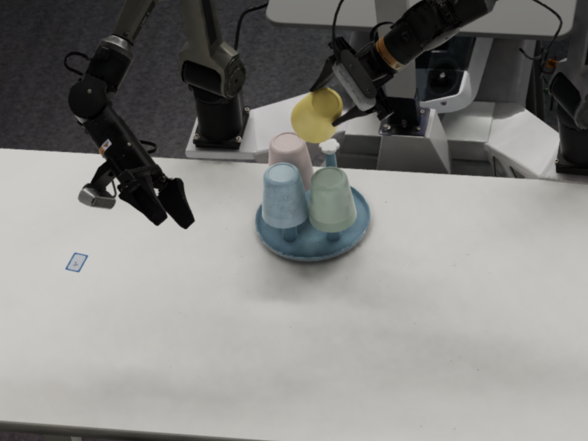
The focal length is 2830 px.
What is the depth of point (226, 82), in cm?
449.6
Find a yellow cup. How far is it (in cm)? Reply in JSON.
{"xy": [320, 113], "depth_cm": 428.9}
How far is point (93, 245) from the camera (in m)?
4.47
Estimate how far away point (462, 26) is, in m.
4.18
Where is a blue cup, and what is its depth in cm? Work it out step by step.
Location: (291, 207)
Endpoints: (285, 162), (285, 228)
Size in the image = 228 − 162 = 66 px
Physical size ≈ 10.1 cm
Distance = focal length × physical size / size in the image = 2830 × 10.1 / 66 = 433.1 cm
